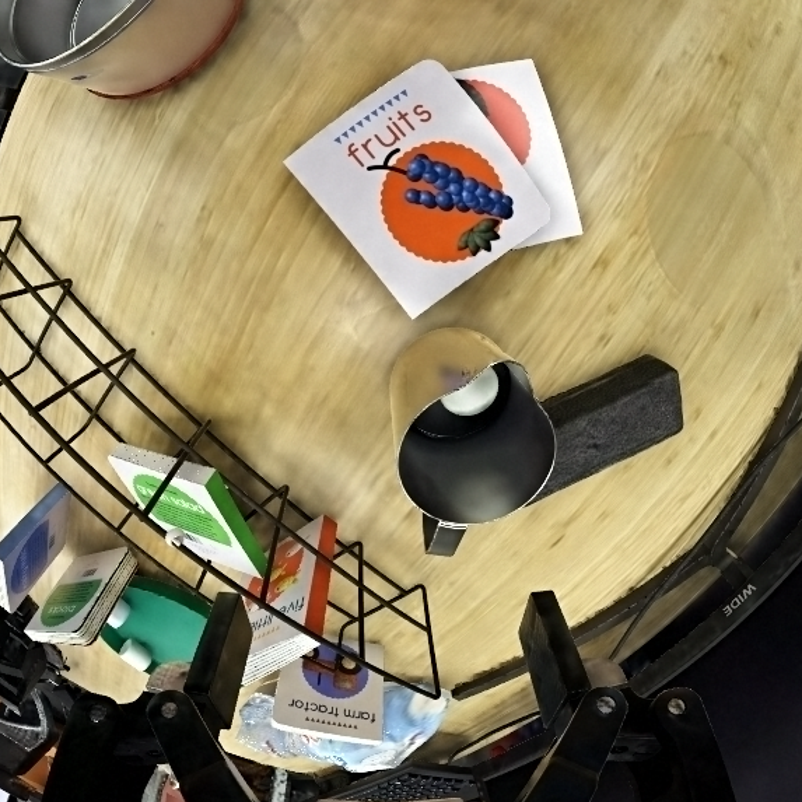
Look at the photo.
fingertip approach distance the black wire holder located at (177,532) (m) = 0.03
move to the white book located at (416,220) in tool frame (m) = right: 0.01, up: 0.11 and forward: 0.11
wrist-cam fingertip alignment to pixel (193,286) (m) = left: 0.11 and up: 0.08
shift to point the gripper at pixel (491,90) (m) = right: 0.05 and up: 0.19
pixel (338,612) height off gripper centerline, wrist view (m) = down: 0.19
the cup located at (445,484) along-axis offset from the fingertips (m) = 0.09
the black wire holder located at (177,532) horizontal side vs hand = left
